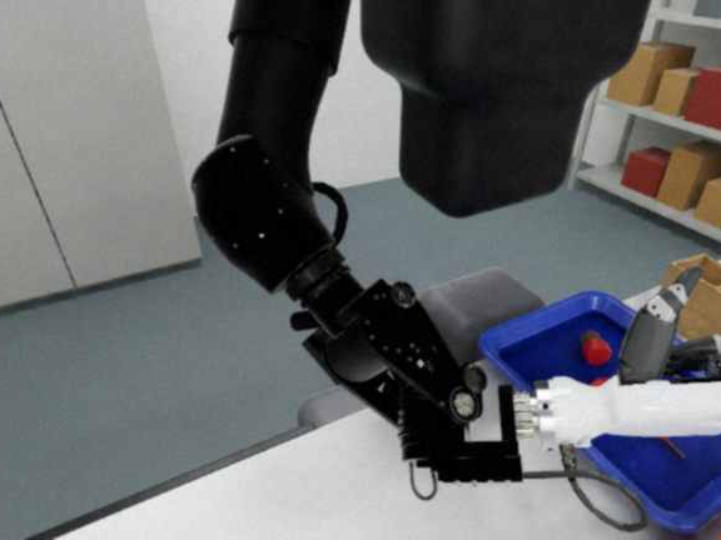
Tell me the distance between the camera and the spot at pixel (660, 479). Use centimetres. ~43.0 cm
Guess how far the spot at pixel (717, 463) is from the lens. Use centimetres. ~44.1 cm
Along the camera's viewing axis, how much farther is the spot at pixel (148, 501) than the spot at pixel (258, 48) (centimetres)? ~6.3 cm
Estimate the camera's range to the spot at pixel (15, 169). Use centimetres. ~162.5 cm
